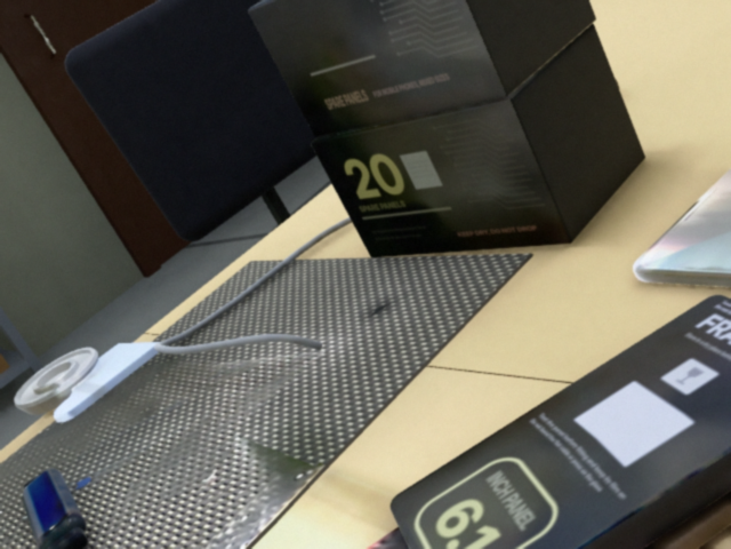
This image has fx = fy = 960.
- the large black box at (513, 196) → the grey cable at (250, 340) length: 7.4 in.
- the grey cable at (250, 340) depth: 24.0 in.
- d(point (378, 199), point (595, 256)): 6.8 in.
